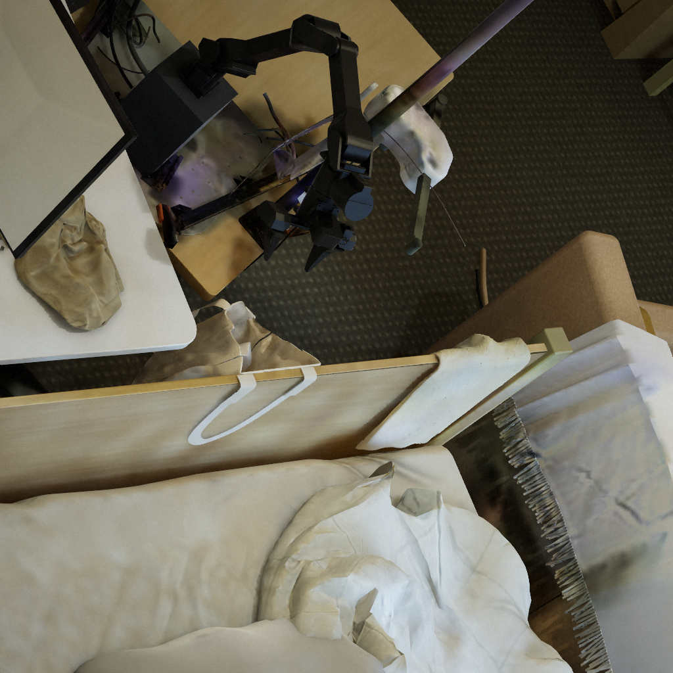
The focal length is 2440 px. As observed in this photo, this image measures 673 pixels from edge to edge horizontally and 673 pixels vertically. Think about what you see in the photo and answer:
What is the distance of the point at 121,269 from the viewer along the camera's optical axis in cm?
429.7

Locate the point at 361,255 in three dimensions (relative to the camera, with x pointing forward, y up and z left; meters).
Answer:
(6.256, 0.206, -0.063)

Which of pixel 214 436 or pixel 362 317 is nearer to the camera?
pixel 214 436

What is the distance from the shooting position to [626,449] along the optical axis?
17.429ft

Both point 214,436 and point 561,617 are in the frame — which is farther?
point 561,617

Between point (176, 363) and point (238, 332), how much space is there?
247mm

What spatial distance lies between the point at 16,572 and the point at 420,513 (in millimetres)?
920

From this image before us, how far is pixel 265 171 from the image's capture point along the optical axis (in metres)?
5.004

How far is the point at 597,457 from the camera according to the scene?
537.2cm

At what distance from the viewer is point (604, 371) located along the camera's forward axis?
5.382 meters

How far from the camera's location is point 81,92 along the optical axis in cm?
367.4

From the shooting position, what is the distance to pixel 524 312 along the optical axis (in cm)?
564.1

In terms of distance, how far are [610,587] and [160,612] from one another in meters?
1.273

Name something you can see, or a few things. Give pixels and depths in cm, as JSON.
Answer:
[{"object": "tote bag", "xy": [213, 340], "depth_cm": 442.3}, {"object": "towel", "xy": [430, 399], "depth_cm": 477.8}]

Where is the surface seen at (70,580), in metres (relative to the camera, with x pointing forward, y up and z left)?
(4.298, -0.430, 0.468)

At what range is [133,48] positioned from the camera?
4.884 meters

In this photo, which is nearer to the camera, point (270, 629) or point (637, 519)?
point (270, 629)

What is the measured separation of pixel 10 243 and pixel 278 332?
2.092 meters
